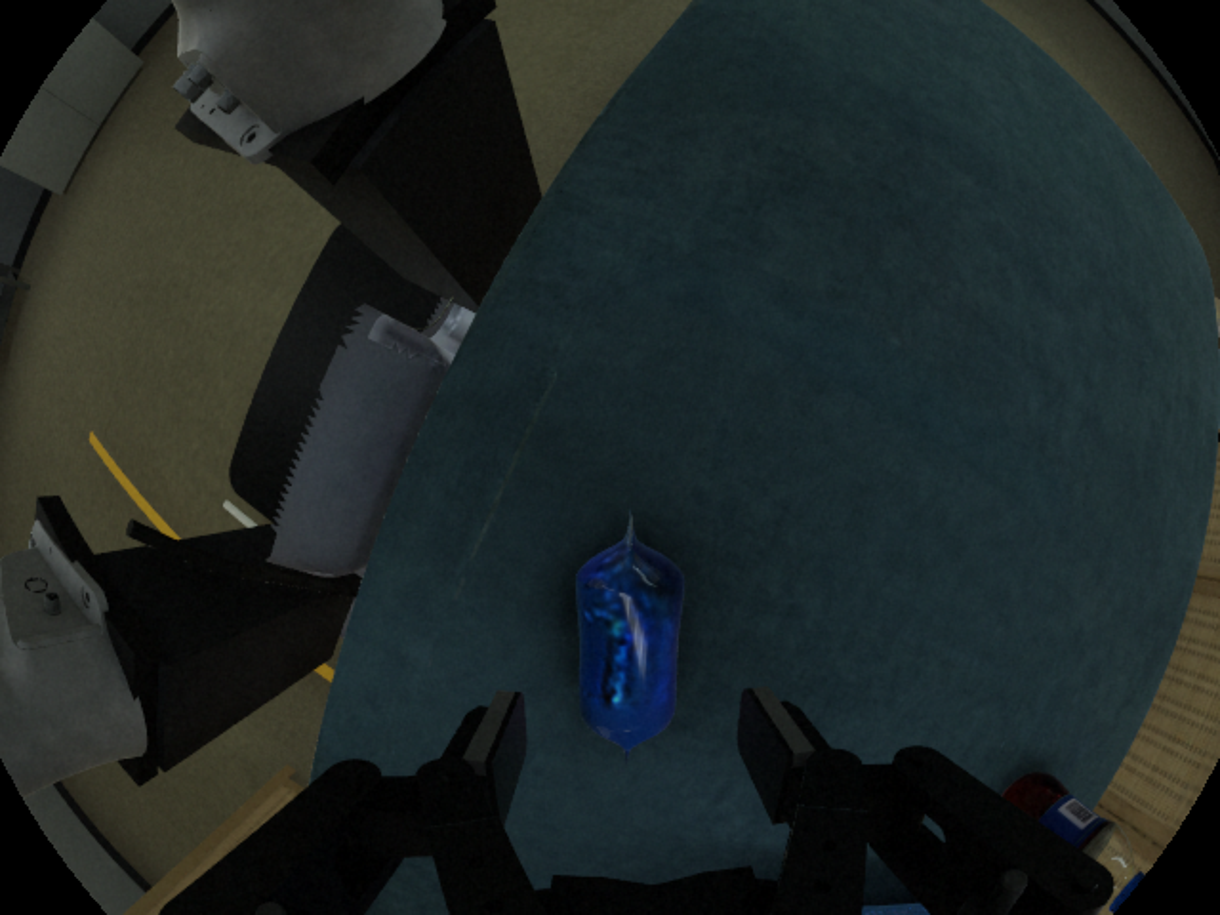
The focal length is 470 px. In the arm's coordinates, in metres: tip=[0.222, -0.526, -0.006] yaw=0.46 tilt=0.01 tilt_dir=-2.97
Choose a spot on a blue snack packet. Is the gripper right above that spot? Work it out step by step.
Blue snack packet: pixel (614, 582)
Where the gripper would land: (629, 665)
Gap right in the image ~ -0.005 m
Gap up in the image ~ 0.030 m
Image right, in the arm's axes = (cos(yaw), sin(yaw)) = (cos(0.46), sin(0.46)) = (0.896, 0.444)
Image up, in the arm's axes = (-sin(yaw), cos(yaw)) = (-0.444, 0.896)
Move = gap right * image right + gap up * image up = -0.005 * (0.896, 0.444) + 0.030 * (-0.444, 0.896) = (-0.018, 0.025) m
Target = tip + move = (0.222, -0.526) + (-0.018, 0.025) = (0.204, -0.501) m
Distance to move = sqrt((-0.018)**2 + 0.025**2) = 0.031 m
Lined up (within 0.02 m)? 0.031 >= 0.02, so no
